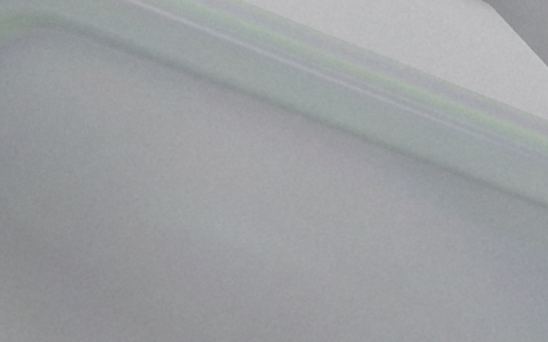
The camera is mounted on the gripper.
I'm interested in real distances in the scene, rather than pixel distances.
1. Give an estimate of the distance between the spot at (464,149) and the spot at (87,169). Tell me briefly.
About 4.1 centimetres apart.
2. How much distance separates the camera from the spot at (262,157)? Tell me briefly.
Roughly 9.8 centimetres.
3. the depth at the spot at (226,292)? Tell me briefly.
10.4 centimetres.
4. Find the real distance, not the image one, between the spot at (393,321) and the spot at (226,292). Tell me briefly.
About 2.0 centimetres apart.
5. From where this photo was taken, how far away is the spot at (464,149)? Tell me briefly.
9.1 centimetres, roughly.
6. Along the viewing direction, how far away is the spot at (146,3)? Tell me briefly.
9.0 centimetres from the camera.
7. The spot at (87,169) — depth? Answer in a sentence.
It's roughly 10.1 centimetres from the lens.
8. In this image, is the spot at (225,298) over 4.7 centimetres away from the camera? Answer yes or no.
Yes
